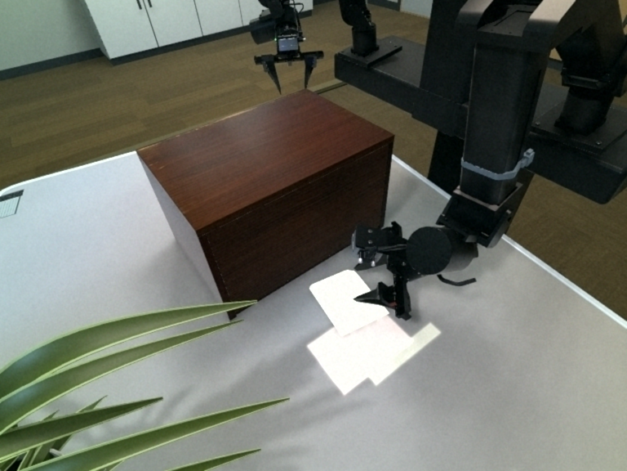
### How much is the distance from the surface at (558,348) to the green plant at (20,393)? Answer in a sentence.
Measured in 3D, the distance from the surface at (558,348) to the green plant at (20,393) is 25.0 inches.

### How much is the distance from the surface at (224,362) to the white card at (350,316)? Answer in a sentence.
Measured in 3D, the distance from the surface at (224,362) to the white card at (350,316) is 8.3 inches.

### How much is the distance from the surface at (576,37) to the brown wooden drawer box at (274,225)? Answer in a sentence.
Measured in 3D, the distance from the surface at (576,37) to the brown wooden drawer box at (274,225) is 16.7 inches.

